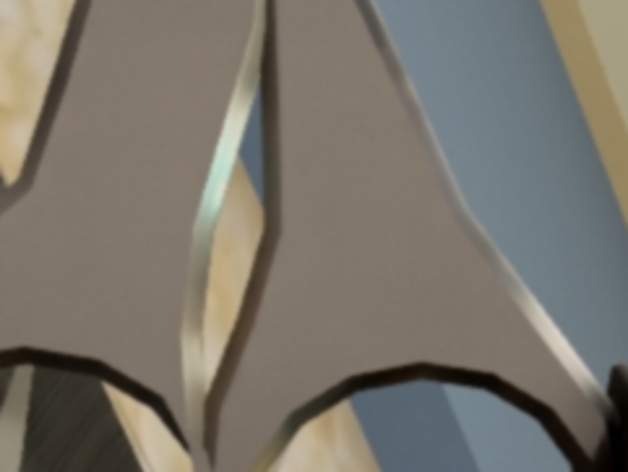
How far is pixel x=162, y=462 away from the cream handled scissors at x=97, y=256 in millimetres? Digits only. 961
Tell me the distance from the viewpoint to the cream handled scissors at x=97, y=256. Give it in millimetres. Digits only. 99
What distance is pixel x=256, y=191 from the camera at in millimetres? Digits only. 1318
